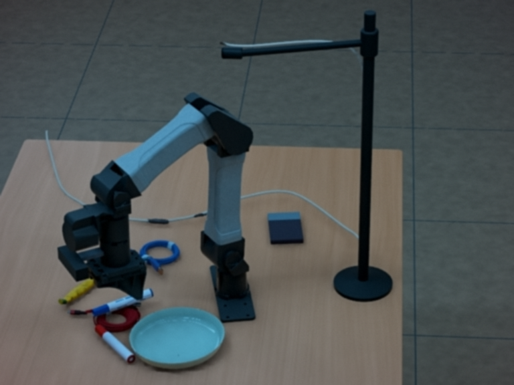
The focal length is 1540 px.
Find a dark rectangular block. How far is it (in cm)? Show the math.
Pixel: (280, 222)
Edge pixels: (269, 229), (301, 227)
Apparent size = sqrt((301 - 269)^2 + (229 - 227)^2) = 32 px
True size: about 7.1 cm
Depth = focal length * true size / apparent size = 1540 * 7.1 / 32 = 341.7 cm
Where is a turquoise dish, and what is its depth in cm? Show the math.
Pixel: (200, 330)
Edge pixels: (129, 338), (223, 338)
Apparent size = 223 - 129 = 94 px
True size: about 18.0 cm
Depth = focal length * true size / apparent size = 1540 * 18.0 / 94 = 294.9 cm
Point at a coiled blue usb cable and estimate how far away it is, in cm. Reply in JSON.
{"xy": [152, 261], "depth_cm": 316.5}
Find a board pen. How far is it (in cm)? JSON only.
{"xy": [148, 293], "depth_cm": 304.8}
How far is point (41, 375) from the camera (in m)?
2.878
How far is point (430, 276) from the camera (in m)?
4.464
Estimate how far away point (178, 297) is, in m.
3.093
